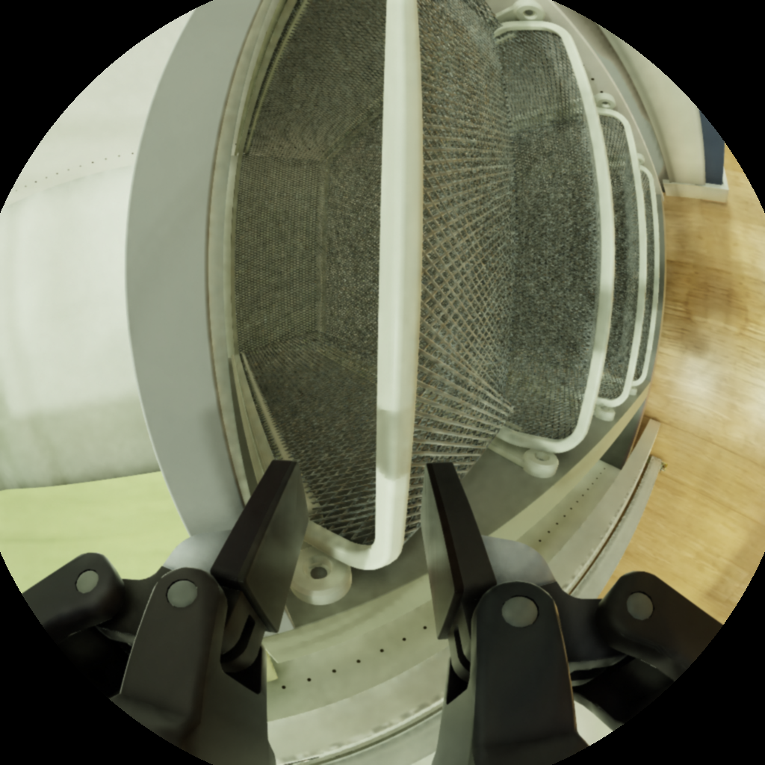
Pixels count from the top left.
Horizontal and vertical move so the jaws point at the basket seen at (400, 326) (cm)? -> To aim the arm at the basket seen at (400, 326), jog it 1.0 centimetres right and 4.1 centimetres up.
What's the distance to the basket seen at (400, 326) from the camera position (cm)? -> The image puts the basket seen at (400, 326) at a depth of 7.2 centimetres.
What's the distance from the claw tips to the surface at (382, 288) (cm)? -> Right now, the surface at (382, 288) is 5.4 centimetres from the gripper tips.
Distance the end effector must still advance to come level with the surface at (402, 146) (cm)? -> Only counting the approach direction, the surface at (402, 146) is forward of the fingertip plane by 1.3 centimetres.
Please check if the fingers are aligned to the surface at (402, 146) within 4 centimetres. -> no
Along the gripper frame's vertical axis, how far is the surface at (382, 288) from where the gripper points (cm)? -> In the tool frame, the vertical correction needed to align with the surface at (382, 288) is 5.1 centimetres up.
